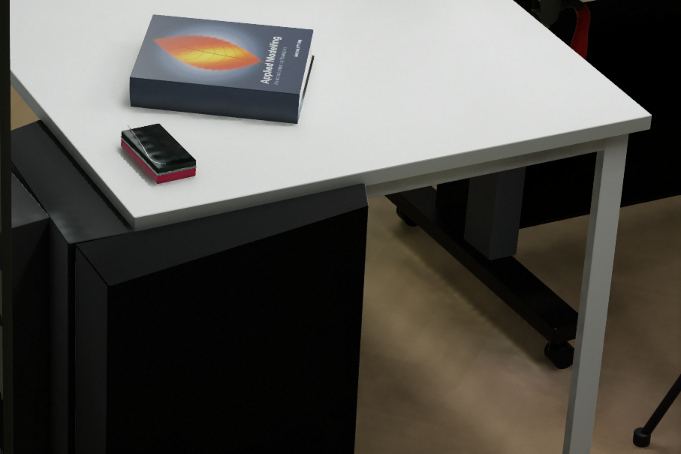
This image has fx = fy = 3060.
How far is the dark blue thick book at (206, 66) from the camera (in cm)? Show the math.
Real size ~ 24.5 cm
Edges: (136, 59), (309, 77)
Size in pixels = sqrt((309 - 136)**2 + (77 - 59)**2) = 174 px
Distance from the camera = focal length * real size / size in pixels = 3060 * 24.5 / 174 = 430.9 cm
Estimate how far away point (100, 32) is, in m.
4.464
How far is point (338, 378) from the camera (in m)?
4.201
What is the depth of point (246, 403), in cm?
411.9
